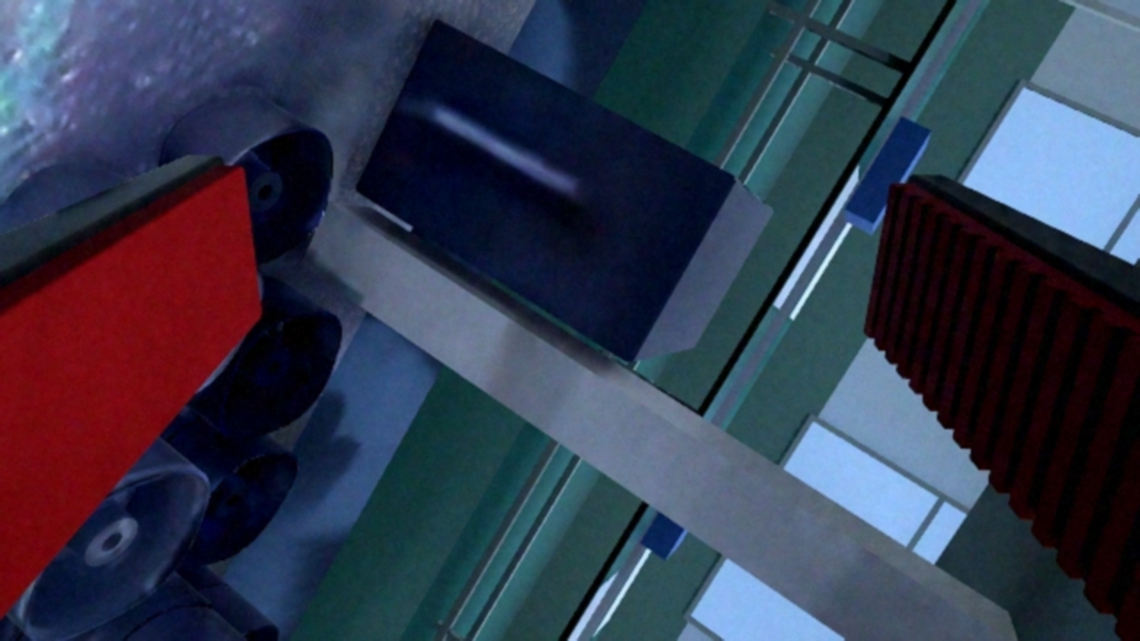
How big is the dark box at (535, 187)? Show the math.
True span ≈ 26.6 cm
Endpoints: (392, 108), (724, 293)
Span in pixels = √((724 - 392)² + (293 - 108)²) = 380 px
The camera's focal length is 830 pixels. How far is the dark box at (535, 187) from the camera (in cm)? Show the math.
Depth = focal length · true span / span in pixels = 830 · 26.6 / 380 = 58.1 cm
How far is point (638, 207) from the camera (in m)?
0.502
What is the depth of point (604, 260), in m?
0.510
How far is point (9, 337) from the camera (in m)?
0.062
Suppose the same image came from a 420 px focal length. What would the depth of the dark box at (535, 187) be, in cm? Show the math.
Depth = focal length · true span / span in pixels = 420 · 26.6 / 380 = 29.4 cm
